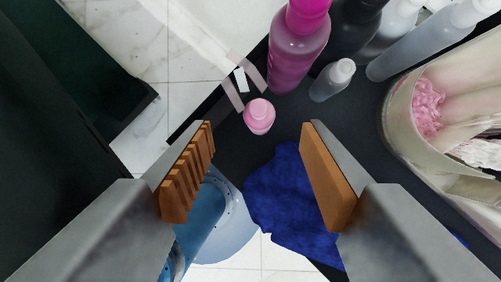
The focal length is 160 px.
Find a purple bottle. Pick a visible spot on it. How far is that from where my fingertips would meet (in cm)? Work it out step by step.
Where the fingertips would meet: pixel (256, 135), depth ≈ 7.1 cm
Purple bottle: pixel (285, 66), depth ≈ 15.6 cm
Forward = object depth - fingertip depth = 15.6 - 7.1 = 8.5 cm
Right of the fingertips ≈ 3.2 cm
Down from the fingertips ≈ -7.1 cm
Distance = sqrt(forward^2 + right^2 + down^2) = sqrt(8.5^2 + 3.2^2 + (-7.1)^2) = 11.5 cm
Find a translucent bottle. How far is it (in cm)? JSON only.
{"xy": [433, 32], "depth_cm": 14.7}
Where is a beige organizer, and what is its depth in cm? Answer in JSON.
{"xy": [473, 91], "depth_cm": 17.0}
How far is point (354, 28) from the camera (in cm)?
14.9
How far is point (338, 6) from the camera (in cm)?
15.0
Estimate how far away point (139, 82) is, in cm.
85.5
